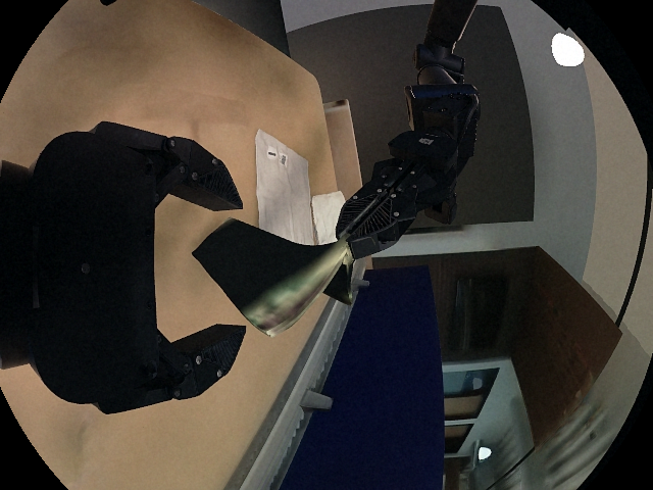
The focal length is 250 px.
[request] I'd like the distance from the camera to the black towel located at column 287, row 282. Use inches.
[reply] 7.5 inches
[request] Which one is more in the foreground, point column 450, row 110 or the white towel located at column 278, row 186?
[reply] Point column 450, row 110
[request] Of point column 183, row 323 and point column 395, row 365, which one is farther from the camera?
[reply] Point column 395, row 365
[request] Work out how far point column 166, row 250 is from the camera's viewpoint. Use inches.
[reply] 11.5 inches
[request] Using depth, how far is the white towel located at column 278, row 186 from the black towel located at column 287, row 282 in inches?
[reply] 17.3 inches
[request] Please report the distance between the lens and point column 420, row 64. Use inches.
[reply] 17.7 inches
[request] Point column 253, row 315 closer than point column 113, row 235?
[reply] Nope
